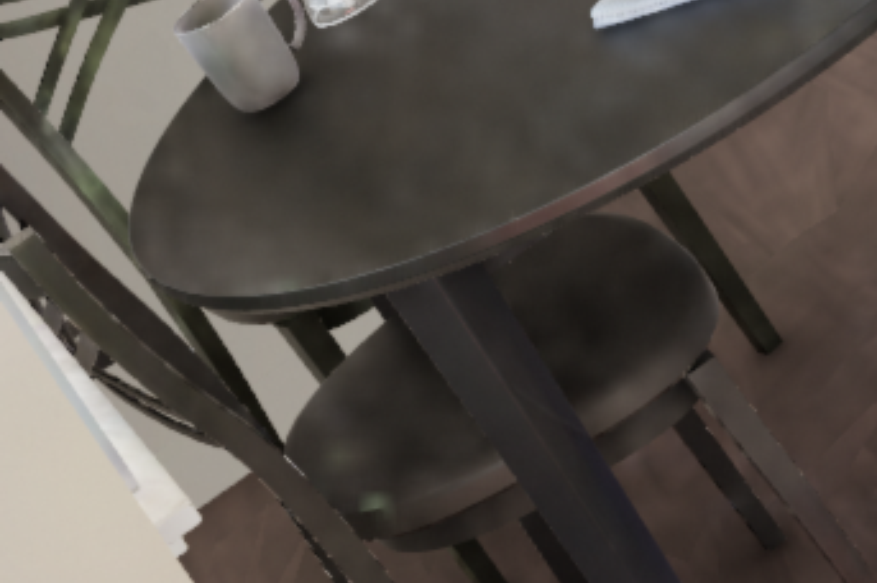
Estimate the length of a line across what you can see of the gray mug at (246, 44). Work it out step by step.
Physical size: about 11.8 cm
Edge pixels: (207, 74), (301, 3)
Apparent size = sqrt((301 - 207)^2 + (74 - 3)^2) = 118 px
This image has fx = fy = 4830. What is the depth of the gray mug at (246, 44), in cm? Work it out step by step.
Depth = focal length * physical size / apparent size = 4830 * 11.8 / 118 = 483.0 cm
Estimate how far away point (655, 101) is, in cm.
420.5
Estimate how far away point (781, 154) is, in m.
5.965
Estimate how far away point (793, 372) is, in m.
5.415
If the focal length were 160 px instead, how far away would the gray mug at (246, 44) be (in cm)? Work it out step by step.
Depth = focal length * physical size / apparent size = 160 * 11.8 / 118 = 16.0 cm
